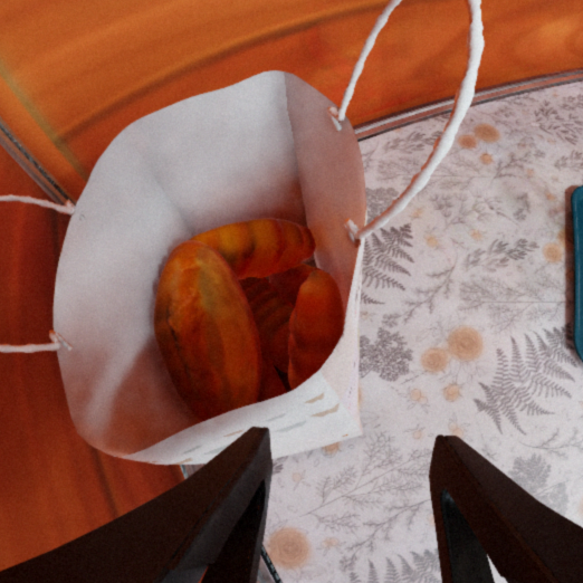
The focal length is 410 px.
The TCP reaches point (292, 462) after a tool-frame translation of 0.069 metres to the left, 0.238 metres down and 0.224 metres forward.
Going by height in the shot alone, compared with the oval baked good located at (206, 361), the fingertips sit lower.
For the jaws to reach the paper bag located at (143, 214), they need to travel 0.156 metres to the left, 0.026 metres up and 0.190 metres forward.
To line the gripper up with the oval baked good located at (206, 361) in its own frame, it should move 0.102 metres to the left and 0.066 metres down.
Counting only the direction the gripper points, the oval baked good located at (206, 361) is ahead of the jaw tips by 0.145 metres.
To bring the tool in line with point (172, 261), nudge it left.
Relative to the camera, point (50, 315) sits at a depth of 0.300 metres.
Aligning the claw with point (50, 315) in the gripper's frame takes 0.281 metres to the left and 0.056 metres down.
